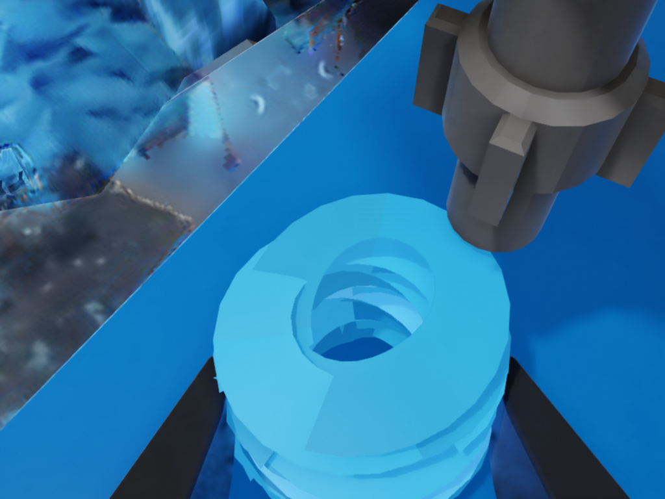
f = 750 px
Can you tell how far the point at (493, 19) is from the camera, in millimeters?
81 millimeters

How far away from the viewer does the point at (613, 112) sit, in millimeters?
81 millimeters

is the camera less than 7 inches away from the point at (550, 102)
yes

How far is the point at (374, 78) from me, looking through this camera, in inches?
7.2 inches

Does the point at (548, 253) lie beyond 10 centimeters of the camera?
yes

